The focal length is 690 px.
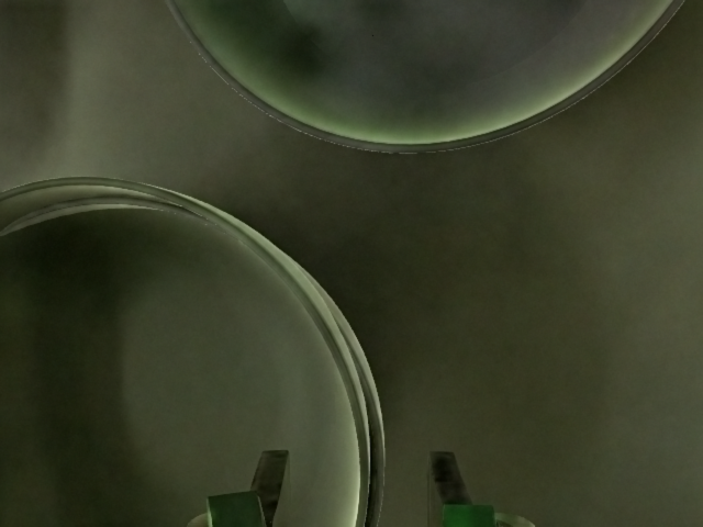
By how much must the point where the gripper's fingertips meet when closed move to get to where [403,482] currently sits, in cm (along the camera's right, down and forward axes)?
(2.0, 3.3, 10.2)

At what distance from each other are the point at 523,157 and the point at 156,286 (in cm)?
14.7

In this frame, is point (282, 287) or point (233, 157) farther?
point (233, 157)

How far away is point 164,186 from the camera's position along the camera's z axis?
0.284 m

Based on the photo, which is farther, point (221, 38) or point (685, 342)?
point (685, 342)

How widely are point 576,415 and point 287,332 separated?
115mm

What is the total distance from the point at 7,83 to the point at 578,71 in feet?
0.757

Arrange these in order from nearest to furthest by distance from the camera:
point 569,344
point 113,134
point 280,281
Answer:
point 280,281, point 569,344, point 113,134

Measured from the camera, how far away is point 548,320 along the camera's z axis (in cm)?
26.1

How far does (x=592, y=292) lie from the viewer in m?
0.256

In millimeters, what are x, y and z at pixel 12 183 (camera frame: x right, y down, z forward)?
(-147, -34, 297)

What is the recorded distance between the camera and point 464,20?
247 mm

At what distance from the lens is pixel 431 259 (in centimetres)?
26.6

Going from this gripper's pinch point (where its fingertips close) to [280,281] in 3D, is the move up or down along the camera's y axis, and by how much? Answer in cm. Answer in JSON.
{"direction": "up", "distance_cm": 5.1}

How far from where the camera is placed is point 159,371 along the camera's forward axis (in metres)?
0.271

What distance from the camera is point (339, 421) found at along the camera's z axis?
24.2 centimetres

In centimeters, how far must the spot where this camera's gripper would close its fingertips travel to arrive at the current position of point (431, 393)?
9.9

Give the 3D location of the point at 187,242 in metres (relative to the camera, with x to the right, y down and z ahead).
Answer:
(-0.060, -0.008, 0.250)

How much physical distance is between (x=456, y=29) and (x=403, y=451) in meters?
0.165

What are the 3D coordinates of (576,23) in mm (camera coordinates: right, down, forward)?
(75, -80, 229)

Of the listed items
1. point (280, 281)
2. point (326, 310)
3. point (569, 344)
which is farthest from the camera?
point (569, 344)

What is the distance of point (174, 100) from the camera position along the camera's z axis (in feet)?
0.910

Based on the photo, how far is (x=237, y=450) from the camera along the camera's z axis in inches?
10.60

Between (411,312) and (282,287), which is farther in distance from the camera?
(411,312)

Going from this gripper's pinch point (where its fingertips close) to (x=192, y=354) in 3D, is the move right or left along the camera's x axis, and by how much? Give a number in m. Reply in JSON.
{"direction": "left", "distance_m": 0.064}

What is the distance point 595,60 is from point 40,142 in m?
0.223

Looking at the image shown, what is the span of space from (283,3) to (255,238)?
0.098m
